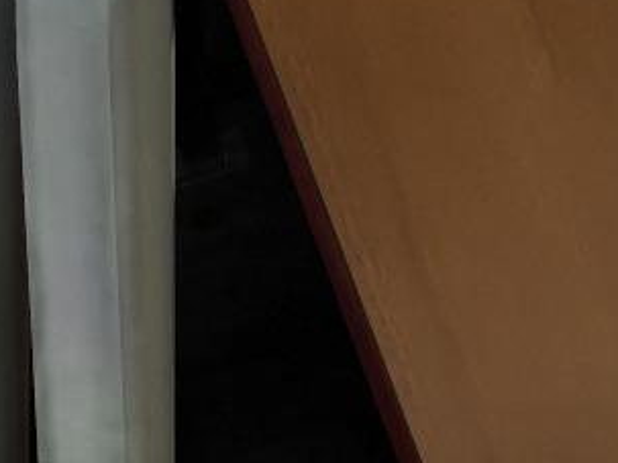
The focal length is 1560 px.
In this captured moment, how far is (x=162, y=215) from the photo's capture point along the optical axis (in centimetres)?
11.2

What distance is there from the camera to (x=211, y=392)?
4.028 ft

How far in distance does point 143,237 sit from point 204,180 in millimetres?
1178

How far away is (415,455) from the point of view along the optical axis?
365mm

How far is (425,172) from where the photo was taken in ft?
1.247

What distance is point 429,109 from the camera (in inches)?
15.14

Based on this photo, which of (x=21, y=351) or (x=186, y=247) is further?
(x=186, y=247)

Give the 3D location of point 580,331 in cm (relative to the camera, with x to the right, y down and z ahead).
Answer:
(6.3, 2.4, 37.3)

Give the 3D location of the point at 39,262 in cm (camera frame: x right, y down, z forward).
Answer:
(-1.7, 0.2, 9.6)

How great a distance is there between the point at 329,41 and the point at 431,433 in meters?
0.099

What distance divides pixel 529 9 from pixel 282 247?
34.53 inches

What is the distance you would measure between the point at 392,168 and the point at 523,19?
0.168 ft

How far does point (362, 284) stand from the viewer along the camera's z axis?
371 mm

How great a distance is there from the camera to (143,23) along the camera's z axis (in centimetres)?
10.1

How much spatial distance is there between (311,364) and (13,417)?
3.695 feet

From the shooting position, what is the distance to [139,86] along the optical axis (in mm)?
99

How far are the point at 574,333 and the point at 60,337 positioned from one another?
287 millimetres

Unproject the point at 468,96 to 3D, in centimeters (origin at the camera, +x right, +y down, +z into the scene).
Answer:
(3.9, -3.3, 38.6)

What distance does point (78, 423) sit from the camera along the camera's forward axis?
0.319 feet
